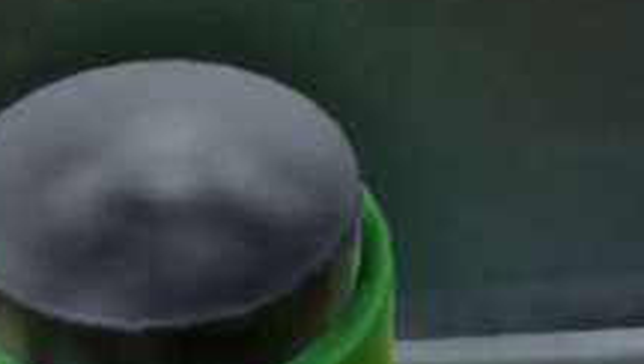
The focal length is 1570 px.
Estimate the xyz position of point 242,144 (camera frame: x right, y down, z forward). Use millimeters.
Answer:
(-3, -1, 63)

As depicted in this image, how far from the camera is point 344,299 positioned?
61 mm

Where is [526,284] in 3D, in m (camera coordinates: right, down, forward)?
(0.013, 0.007, 0.099)

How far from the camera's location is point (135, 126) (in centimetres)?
6.4

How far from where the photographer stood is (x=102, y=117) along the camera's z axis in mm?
64

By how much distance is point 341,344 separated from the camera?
6.0cm

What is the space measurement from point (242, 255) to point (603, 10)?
0.033 m

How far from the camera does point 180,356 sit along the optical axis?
5.7cm

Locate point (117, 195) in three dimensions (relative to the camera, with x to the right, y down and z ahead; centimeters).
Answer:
(-0.8, 0.1, 6.1)

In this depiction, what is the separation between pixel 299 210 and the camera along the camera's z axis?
0.060 meters

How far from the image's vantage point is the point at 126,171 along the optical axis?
0.062 meters

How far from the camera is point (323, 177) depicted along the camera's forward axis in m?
0.062

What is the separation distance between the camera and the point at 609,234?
0.096m
